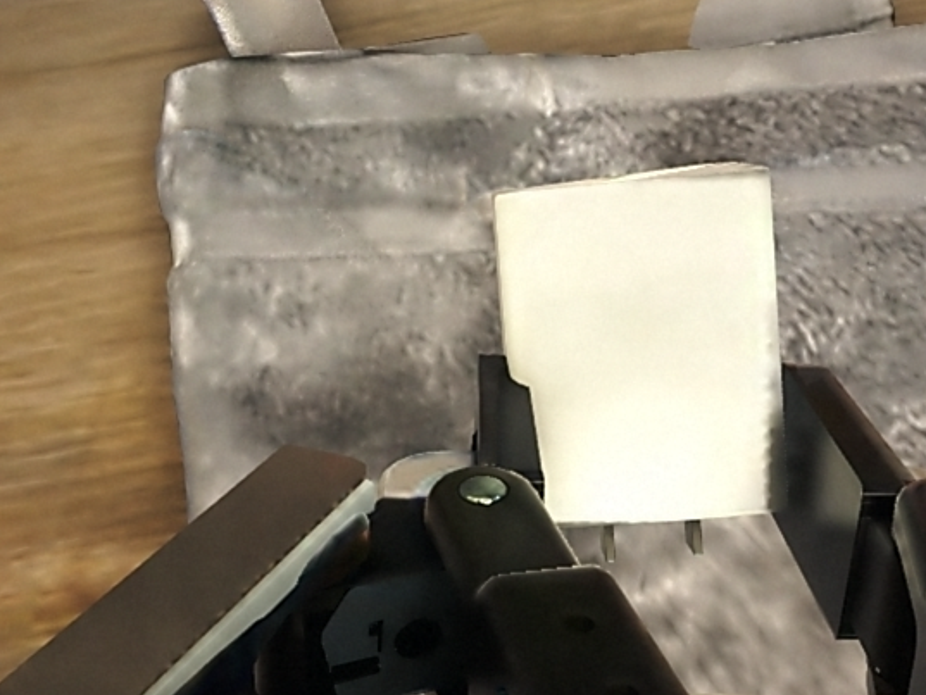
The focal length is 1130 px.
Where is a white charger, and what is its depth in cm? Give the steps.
Pixel: (692, 383)
Edges: (629, 174), (656, 522)
Size in pixels = sqrt((656 - 629)^2 + (522 - 174)^2) = 349 px
True size ≈ 4.8 cm
Distance from the camera = focal length * true size / size in pixels = 1130 * 4.8 / 349 = 15.5 cm
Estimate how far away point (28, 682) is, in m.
0.083
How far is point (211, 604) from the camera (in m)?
0.094
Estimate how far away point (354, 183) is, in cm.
21.6
